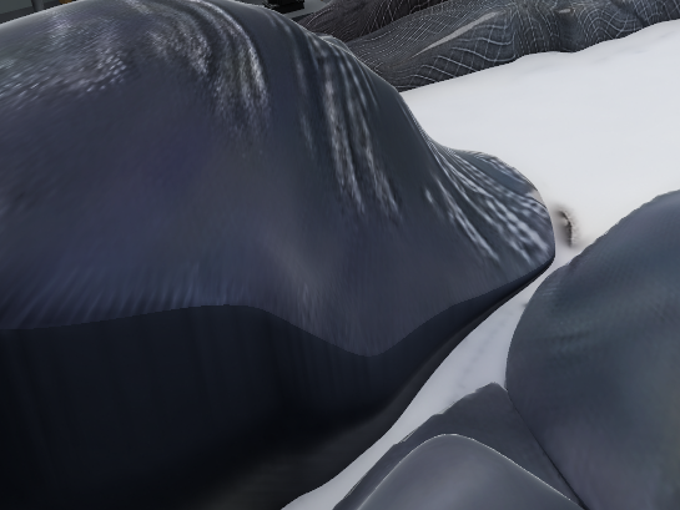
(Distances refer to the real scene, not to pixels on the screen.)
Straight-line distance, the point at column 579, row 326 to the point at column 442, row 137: 50.1 centimeters.
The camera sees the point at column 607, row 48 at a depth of 159.8 centimeters.
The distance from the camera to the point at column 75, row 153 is 81.3 centimeters.
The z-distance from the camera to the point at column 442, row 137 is 140.9 centimeters.
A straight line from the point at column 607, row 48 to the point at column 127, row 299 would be 108.2 centimeters long.
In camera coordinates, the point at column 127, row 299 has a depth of 69.6 centimeters.
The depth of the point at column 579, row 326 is 95.8 centimeters.
